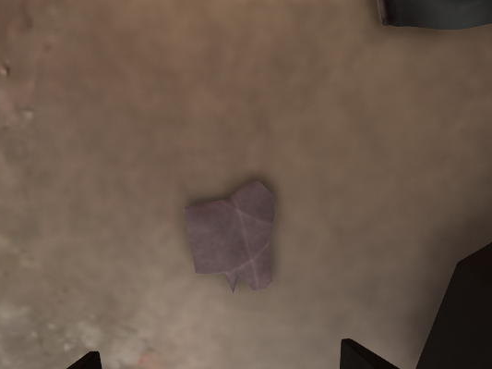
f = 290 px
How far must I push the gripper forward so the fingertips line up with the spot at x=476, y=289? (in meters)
~0.050 m
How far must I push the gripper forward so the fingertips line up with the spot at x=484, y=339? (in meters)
~0.038 m
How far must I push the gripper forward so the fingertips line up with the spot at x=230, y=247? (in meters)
~0.083 m
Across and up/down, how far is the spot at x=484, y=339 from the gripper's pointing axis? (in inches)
5.0 in to the right and 1.0 in down
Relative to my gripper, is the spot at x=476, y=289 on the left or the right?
right
